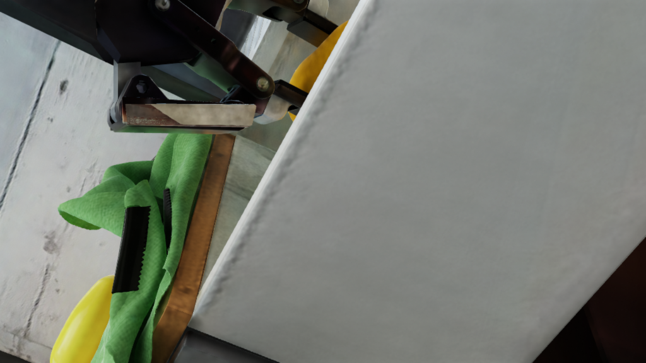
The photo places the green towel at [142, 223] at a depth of 39.1 cm.
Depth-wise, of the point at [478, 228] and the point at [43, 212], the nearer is the point at [478, 228].
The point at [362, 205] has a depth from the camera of 31.6 cm.
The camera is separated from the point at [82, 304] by 55.2 cm.
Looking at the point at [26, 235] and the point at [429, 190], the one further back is the point at [26, 235].
